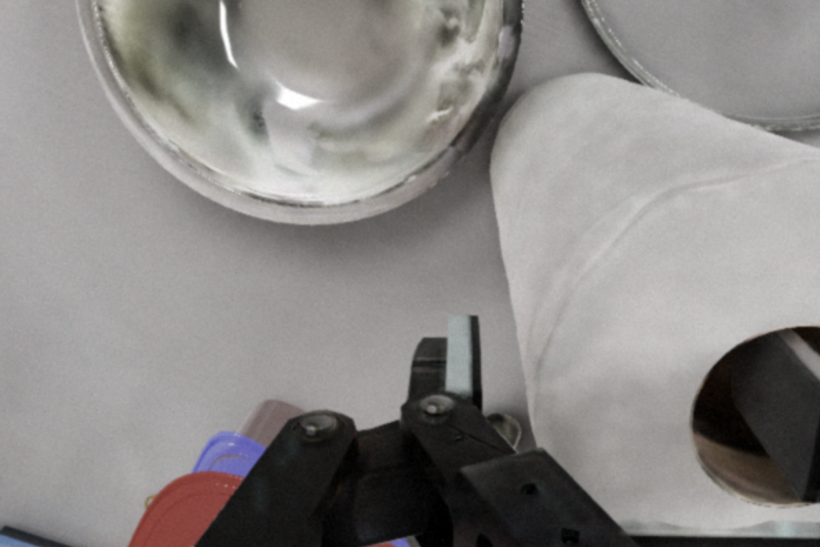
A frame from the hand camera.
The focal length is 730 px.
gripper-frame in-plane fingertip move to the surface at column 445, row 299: Left 4.0 cm, down 9.5 cm.
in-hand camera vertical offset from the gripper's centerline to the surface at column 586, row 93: Up 3.9 cm.
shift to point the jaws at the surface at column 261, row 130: Left 14.0 cm, up 1.0 cm.
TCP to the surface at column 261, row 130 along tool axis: 24.3 cm.
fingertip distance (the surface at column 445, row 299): 27.9 cm.
